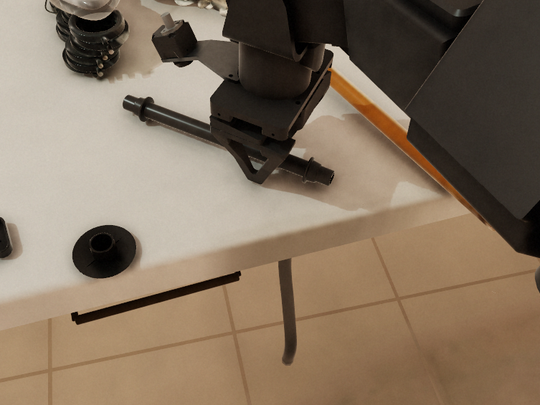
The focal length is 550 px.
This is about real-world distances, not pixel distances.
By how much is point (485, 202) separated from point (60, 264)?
34.4 cm

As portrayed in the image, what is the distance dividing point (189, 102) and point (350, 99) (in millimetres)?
163

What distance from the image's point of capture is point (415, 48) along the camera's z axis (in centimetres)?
25.5

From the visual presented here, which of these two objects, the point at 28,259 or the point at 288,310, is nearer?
the point at 28,259

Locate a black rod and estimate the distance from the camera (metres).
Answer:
[173, 117], 0.519 metres

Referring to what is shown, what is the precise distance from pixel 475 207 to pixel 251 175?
289 millimetres

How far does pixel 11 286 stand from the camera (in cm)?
42.6

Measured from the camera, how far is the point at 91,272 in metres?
0.432

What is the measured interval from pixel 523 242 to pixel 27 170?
0.434 meters

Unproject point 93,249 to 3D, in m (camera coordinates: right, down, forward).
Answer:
(-0.138, 0.037, 0.430)

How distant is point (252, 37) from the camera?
366 mm

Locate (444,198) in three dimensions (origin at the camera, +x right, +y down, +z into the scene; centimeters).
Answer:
(16.3, -0.4, 50.9)

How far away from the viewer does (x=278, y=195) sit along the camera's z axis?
494 millimetres

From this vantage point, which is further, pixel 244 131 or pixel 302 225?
pixel 302 225

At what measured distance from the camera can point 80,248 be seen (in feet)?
1.461

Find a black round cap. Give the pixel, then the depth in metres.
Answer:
[96, 254], 0.431 metres

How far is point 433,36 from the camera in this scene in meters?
0.236

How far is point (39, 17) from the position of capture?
63.5cm

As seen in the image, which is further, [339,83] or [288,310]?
[288,310]
